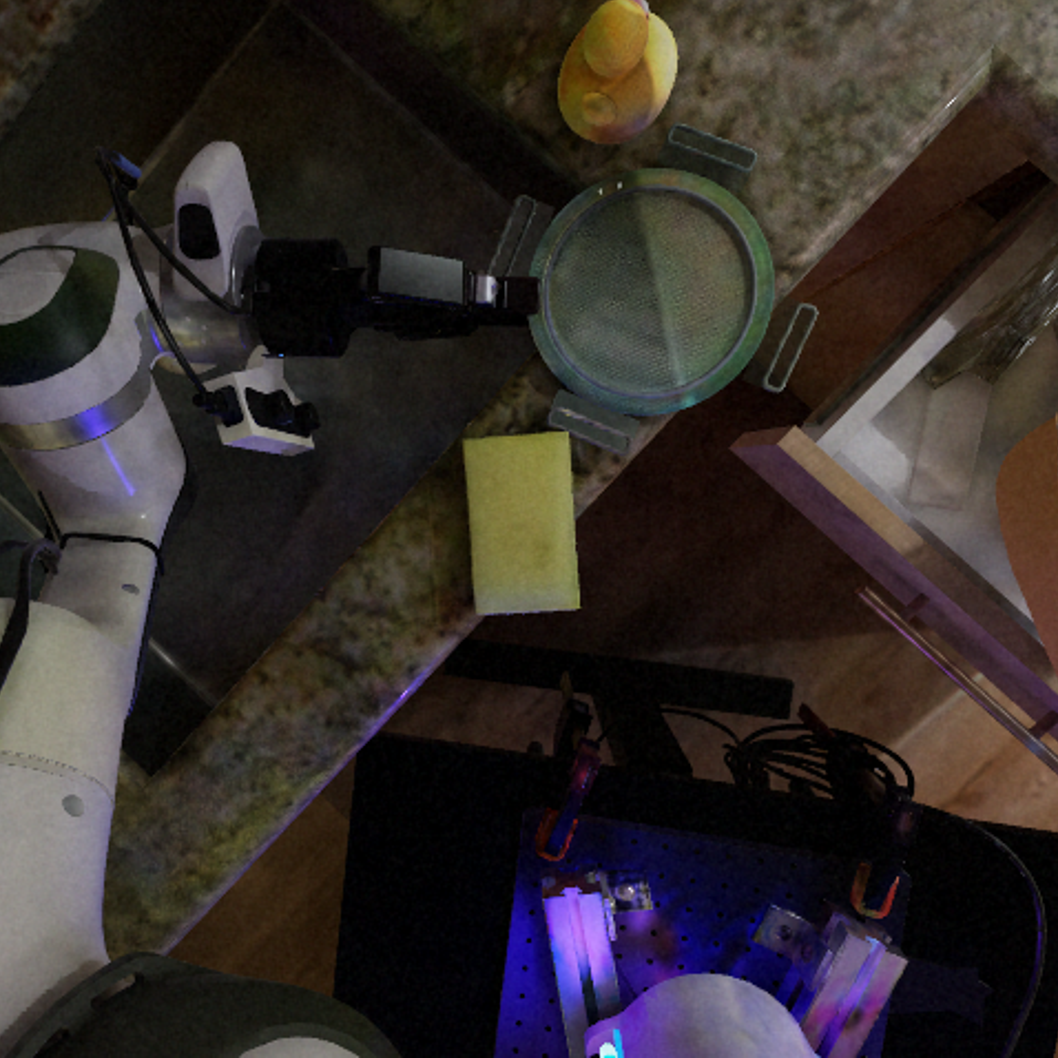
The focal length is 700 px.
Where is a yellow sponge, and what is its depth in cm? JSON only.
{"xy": [512, 547], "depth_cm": 45.2}
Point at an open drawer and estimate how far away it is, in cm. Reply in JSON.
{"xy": [855, 507], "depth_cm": 48.5}
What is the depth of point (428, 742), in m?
0.615
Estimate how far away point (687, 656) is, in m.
1.304
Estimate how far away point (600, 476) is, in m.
0.464
